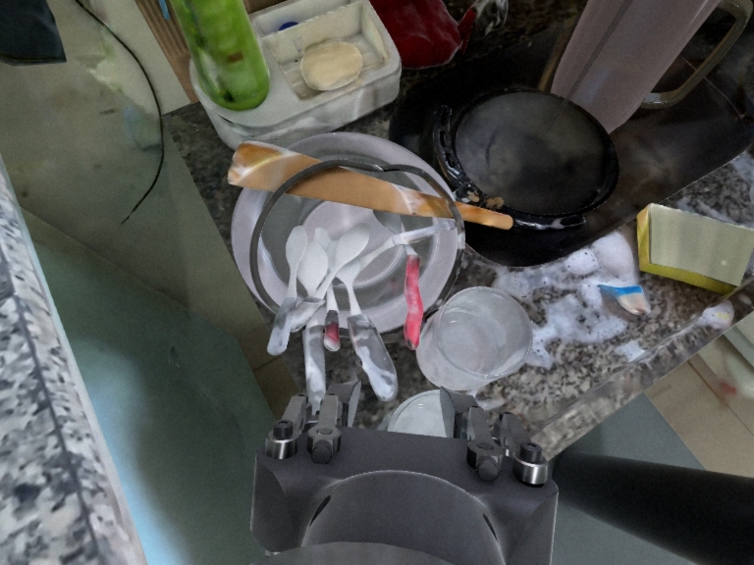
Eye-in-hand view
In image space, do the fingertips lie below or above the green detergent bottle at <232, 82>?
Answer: Below
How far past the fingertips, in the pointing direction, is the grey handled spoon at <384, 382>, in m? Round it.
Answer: 0.08 meters
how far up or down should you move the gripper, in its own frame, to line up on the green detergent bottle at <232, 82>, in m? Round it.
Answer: Up: 0.25 meters
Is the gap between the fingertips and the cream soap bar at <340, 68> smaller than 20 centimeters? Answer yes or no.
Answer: No
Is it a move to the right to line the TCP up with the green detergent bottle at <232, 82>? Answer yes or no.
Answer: No
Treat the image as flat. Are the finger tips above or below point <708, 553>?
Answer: Above
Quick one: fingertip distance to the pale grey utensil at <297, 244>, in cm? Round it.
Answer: 21 centimeters
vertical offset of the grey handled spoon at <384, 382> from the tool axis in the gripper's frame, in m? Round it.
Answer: Down: 0.02 meters
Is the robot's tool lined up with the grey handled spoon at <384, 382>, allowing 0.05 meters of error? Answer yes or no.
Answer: Yes
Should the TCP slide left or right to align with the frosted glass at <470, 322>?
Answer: Right
